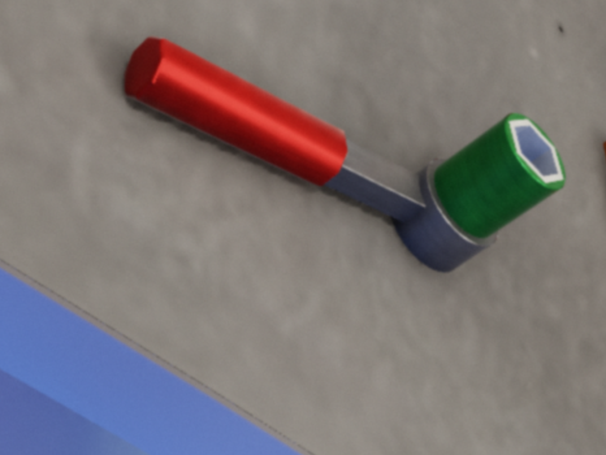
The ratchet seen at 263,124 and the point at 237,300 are 42 millimeters apart.
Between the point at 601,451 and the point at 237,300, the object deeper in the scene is the point at 601,451.
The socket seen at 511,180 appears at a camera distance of 299 millimeters.
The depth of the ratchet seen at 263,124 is 279 millimeters.
